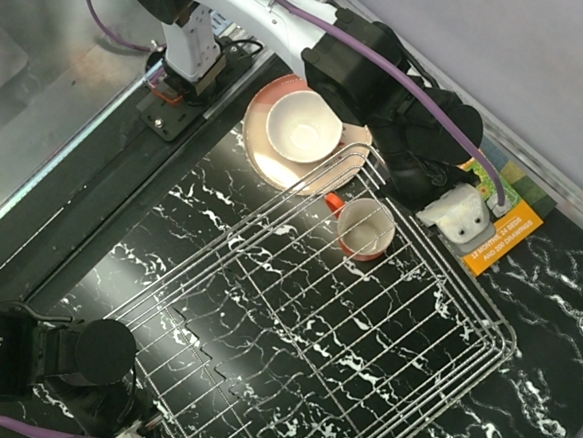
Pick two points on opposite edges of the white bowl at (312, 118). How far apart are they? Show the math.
Actual size ≈ 11.8 cm
Edge pixels: (278, 99), (325, 157)
Apparent size = √((325 − 278)² + (157 − 99)²) = 75 px
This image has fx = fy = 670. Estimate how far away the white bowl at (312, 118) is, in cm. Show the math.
Distance = focal length × actual size ÷ apparent size = 670 × 11.8 ÷ 75 = 105.4 cm
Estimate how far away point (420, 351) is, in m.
1.01
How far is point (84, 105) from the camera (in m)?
1.10
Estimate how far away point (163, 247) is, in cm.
104.5
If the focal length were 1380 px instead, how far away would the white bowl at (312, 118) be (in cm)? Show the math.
Distance = focal length × actual size ÷ apparent size = 1380 × 11.8 ÷ 75 = 217.1 cm
